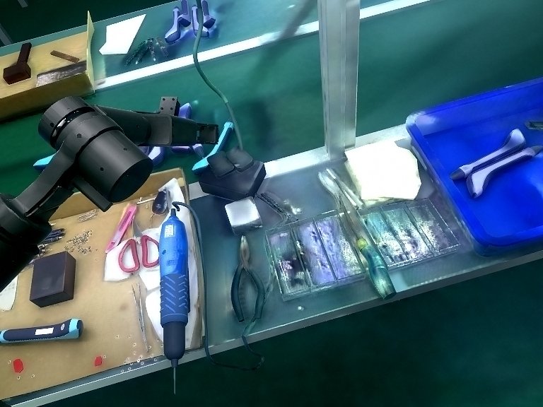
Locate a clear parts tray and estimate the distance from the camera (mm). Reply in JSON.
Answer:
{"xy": [269, 232], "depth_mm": 721}

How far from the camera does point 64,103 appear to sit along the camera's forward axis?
1.355 feet

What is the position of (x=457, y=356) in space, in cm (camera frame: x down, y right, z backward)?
(45.6, 55.3, -125.0)

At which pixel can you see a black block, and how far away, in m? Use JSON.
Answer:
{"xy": [51, 273], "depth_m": 0.709}

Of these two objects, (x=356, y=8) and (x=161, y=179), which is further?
(x=161, y=179)

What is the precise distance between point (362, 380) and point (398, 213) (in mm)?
739

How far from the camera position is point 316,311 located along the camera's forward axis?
646 millimetres

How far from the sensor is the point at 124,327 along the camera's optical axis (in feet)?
2.195

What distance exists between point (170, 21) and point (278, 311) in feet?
3.052

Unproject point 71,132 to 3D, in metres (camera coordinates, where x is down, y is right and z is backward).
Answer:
(-0.068, -0.192, -0.401)

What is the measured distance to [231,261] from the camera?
717 millimetres

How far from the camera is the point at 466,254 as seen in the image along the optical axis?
666mm

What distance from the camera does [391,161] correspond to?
770 millimetres

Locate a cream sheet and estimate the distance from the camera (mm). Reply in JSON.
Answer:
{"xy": [392, 177], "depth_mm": 748}

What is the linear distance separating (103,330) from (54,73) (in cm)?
75.8

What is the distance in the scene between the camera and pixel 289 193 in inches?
30.90

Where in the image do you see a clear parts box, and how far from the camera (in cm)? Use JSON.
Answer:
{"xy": [433, 251], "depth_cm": 65.7}

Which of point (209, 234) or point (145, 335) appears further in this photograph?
point (209, 234)

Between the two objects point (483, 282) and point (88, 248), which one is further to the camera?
point (483, 282)

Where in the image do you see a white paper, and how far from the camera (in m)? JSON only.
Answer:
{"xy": [119, 38], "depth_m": 1.176}

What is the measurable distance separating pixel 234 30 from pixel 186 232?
653 mm

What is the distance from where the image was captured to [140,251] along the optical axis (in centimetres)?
74.3
